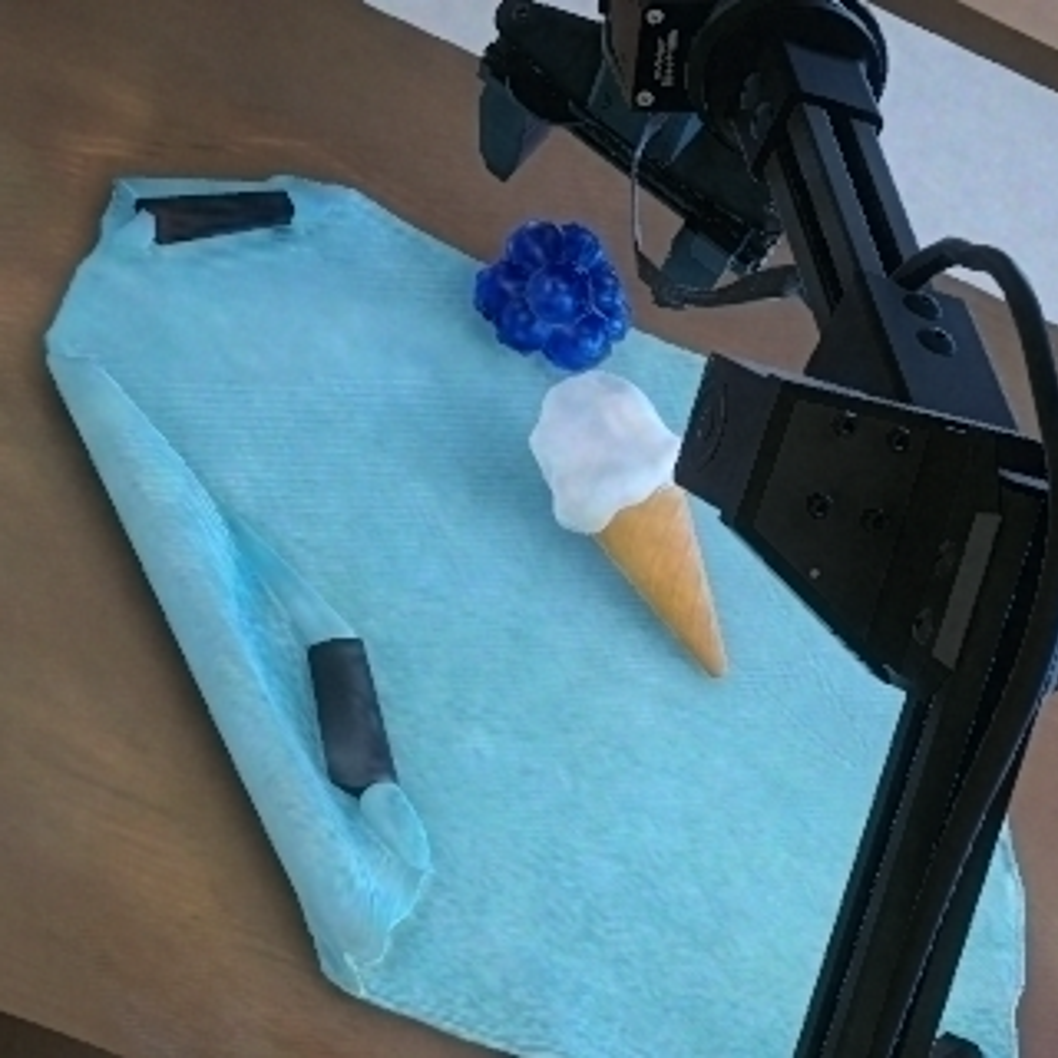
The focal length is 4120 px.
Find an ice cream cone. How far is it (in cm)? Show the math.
Position in the image: (636, 514)
Endpoints: (580, 373), (676, 638)
Apparent size = √((676 - 580)² + (638 - 373)²) = 282 px
Physical size ≈ 7.9 cm
Depth = focal length · physical size / apparent size = 4120 · 7.9 / 282 = 115.4 cm
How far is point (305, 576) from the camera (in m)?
1.111
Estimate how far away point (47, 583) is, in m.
1.068
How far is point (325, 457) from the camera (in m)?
1.148
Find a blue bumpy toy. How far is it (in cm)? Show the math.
Position in the image: (527, 289)
Endpoints: (506, 246), (611, 351)
Apparent size = √((611 - 506)² + (351 - 246)²) = 148 px
Physical size ≈ 4.4 cm
Depth = focal length · physical size / apparent size = 4120 · 4.4 / 148 = 122.5 cm
